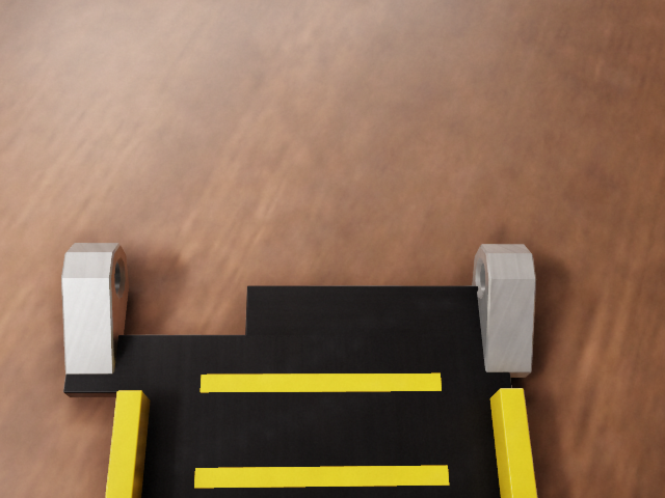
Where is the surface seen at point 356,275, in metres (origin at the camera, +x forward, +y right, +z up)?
(0.132, 0.005, -0.005)

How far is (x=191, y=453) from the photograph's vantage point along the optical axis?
113mm

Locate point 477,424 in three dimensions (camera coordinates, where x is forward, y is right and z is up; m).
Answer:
(0.117, 0.024, -0.029)

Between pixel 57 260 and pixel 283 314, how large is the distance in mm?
43

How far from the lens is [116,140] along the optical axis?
0.142 meters

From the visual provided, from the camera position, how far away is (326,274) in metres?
0.131

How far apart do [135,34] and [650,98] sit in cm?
11.1

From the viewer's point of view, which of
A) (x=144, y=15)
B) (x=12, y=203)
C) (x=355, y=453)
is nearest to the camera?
(x=355, y=453)

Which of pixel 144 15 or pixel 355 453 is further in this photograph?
pixel 144 15

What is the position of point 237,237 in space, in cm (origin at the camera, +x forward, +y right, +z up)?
(13.4, -1.8, 0.2)

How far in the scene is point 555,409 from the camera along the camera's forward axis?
123 millimetres

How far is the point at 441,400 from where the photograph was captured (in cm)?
11.8

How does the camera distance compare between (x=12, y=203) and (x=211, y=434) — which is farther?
(x=12, y=203)

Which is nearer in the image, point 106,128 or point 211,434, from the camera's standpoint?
point 211,434

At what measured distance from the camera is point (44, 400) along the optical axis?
0.120 m

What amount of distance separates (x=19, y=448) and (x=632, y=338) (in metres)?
0.107

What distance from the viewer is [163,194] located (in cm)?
13.7

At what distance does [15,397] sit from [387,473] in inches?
2.49

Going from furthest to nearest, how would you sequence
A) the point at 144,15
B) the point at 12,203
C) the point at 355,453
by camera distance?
the point at 144,15
the point at 12,203
the point at 355,453

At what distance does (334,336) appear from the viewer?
12.2cm

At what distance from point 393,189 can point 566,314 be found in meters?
0.040

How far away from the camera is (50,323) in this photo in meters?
0.125

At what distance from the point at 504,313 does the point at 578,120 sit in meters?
0.052
